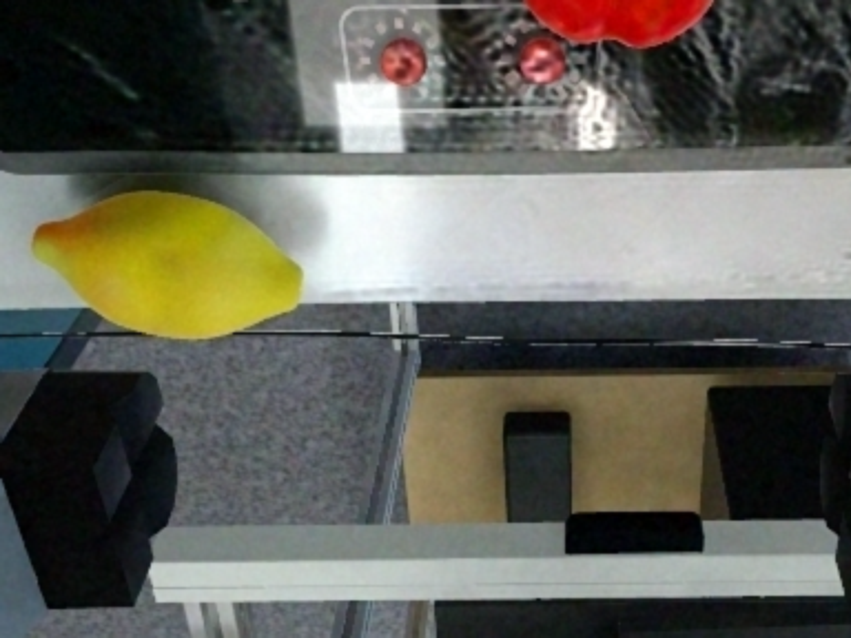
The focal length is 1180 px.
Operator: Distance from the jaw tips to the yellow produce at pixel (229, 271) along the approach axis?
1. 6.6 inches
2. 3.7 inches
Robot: 1. 6.6 inches
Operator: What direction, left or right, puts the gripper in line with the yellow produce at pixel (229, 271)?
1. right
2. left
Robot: 2. left
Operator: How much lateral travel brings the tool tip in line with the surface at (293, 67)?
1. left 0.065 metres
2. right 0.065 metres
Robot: 1. left 0.065 metres
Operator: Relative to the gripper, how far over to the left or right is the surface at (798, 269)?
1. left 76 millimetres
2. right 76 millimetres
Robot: 2. right 76 millimetres
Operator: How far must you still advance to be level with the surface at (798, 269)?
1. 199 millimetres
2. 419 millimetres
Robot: 1. 199 millimetres
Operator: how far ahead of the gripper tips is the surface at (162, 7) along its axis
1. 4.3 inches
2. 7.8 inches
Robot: 2. 7.8 inches
